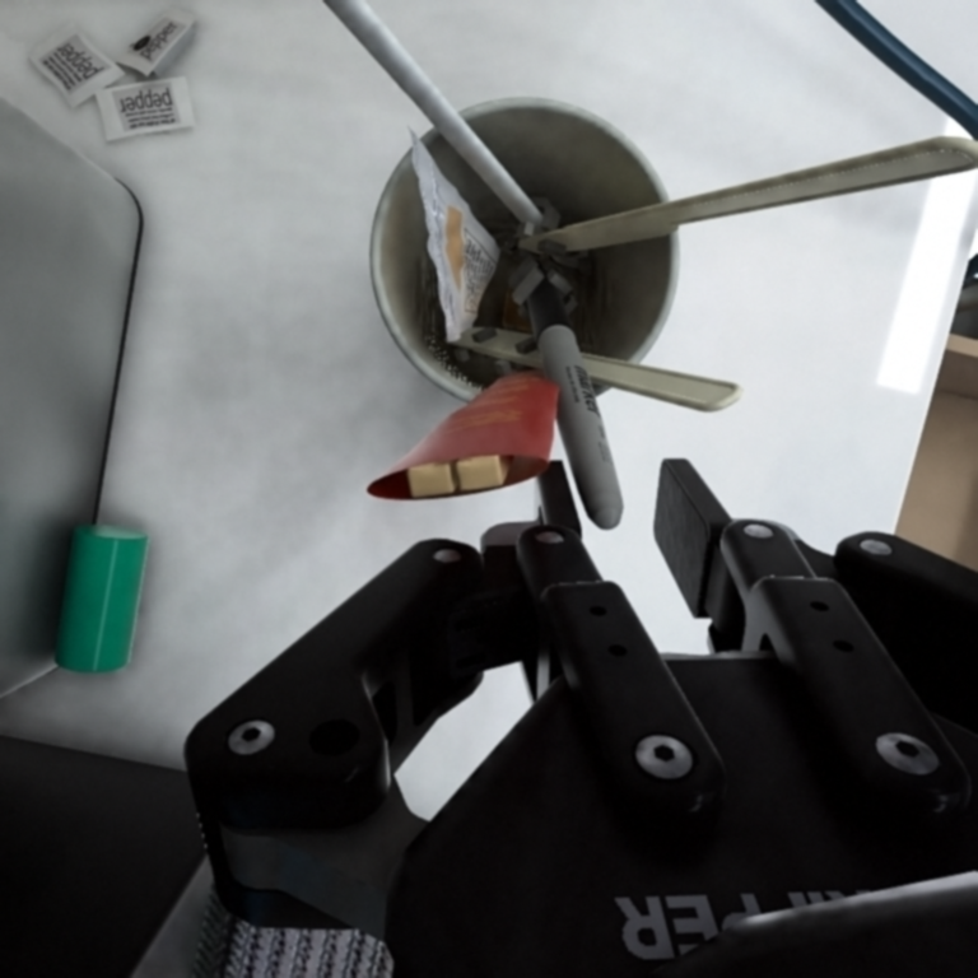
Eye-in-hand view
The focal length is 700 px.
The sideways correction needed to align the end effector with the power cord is 10.6 cm right.
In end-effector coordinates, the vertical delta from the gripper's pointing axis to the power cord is 12.2 cm up.
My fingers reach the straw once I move 5.2 cm left, 9.9 cm up and 3.6 cm forward.
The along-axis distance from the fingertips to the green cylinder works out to 10.0 cm.
